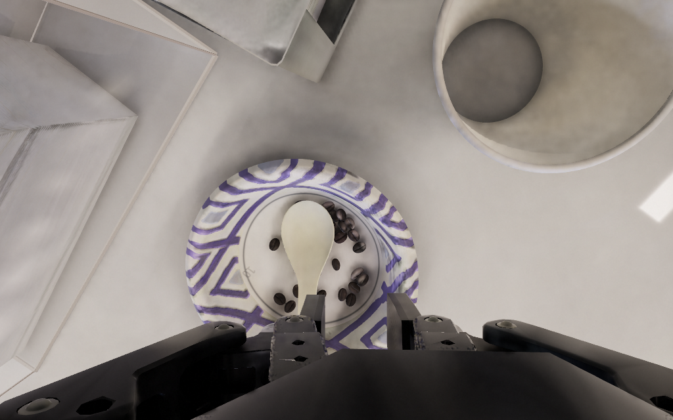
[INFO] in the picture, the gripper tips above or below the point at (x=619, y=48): Below.
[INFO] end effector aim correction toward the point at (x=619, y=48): Right 4.4 inches, up 4.4 inches.
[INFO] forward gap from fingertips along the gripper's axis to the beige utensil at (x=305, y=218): 4.7 inches.
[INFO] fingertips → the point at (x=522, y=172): 6.5 inches.
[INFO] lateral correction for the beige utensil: Left.
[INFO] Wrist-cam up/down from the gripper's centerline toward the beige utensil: Up.
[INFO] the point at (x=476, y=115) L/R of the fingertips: Right.
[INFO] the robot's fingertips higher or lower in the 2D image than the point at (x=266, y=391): Higher.
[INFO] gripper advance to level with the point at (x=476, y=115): 3.7 inches.
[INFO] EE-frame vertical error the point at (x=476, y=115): Up 3.9 inches.
